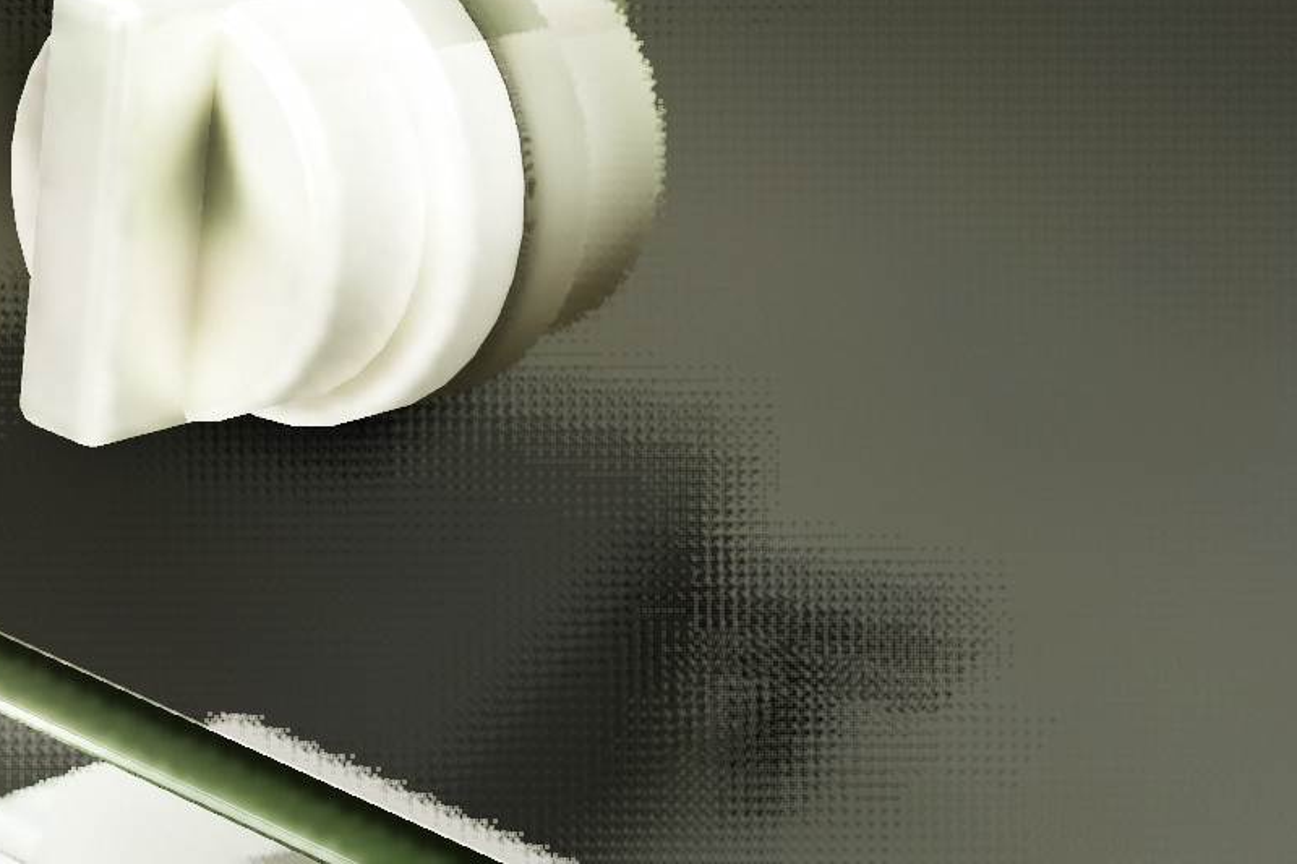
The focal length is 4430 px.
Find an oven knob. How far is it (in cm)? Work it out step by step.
Position in the image: (351, 140)
Opposite edges: (13, 198), (520, 156)
Size in the image = √((520 - 13)² + (198 - 156)²) = 509 px
Physical size ≈ 4.6 cm
Depth = focal length × physical size / size in the image = 4430 × 4.6 / 509 = 40.0 cm
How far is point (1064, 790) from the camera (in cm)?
36.0
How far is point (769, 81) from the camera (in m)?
0.368
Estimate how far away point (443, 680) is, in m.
0.401
